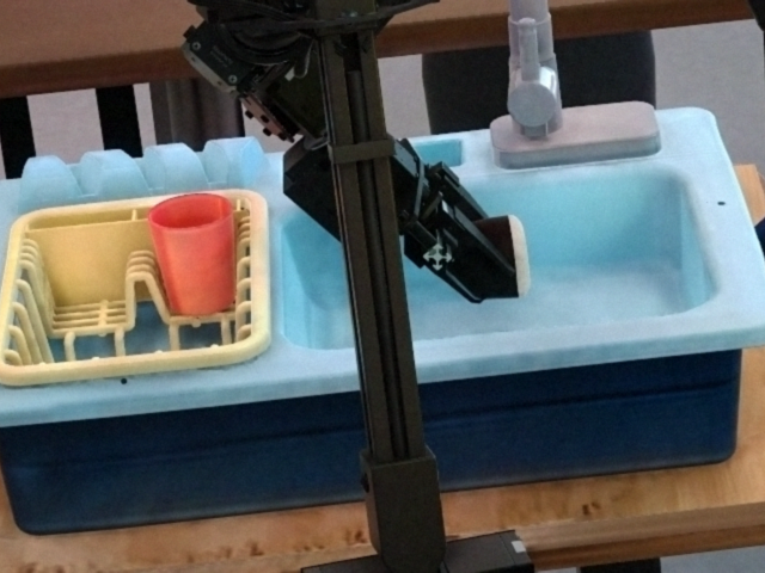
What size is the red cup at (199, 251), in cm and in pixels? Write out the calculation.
Physical size ~ 6.2 cm
Edges: (185, 194), (215, 312)
Apparent size = sqrt((215 - 185)**2 + (312 - 194)**2) = 122 px
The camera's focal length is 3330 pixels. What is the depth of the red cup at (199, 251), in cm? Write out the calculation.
Distance = focal length * physical size / apparent size = 3330 * 6.2 / 122 = 169.2 cm
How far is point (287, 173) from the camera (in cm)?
159.2
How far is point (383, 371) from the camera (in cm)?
131.9
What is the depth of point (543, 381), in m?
1.550
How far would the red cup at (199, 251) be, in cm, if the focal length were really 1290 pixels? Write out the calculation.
Distance = focal length * physical size / apparent size = 1290 * 6.2 / 122 = 65.6 cm
